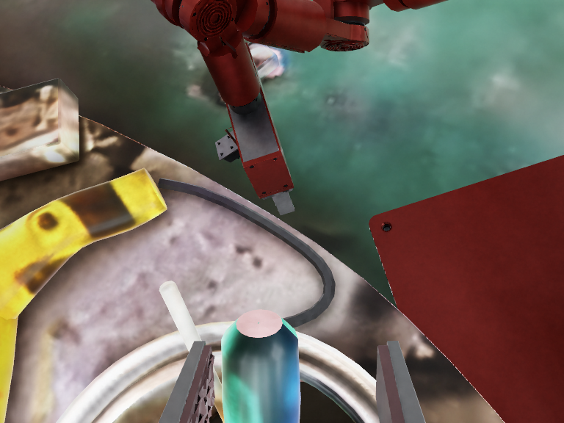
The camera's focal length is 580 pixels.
Looking at the black power cord near (224,203) and the spot at (248,382), the camera sits closer to the spot at (248,382).
The camera sees the spot at (366,304) at a depth of thirty-eight centimetres.
Between the spot at (368,285) and the spot at (212,19), the one lying at greater depth is the spot at (212,19).
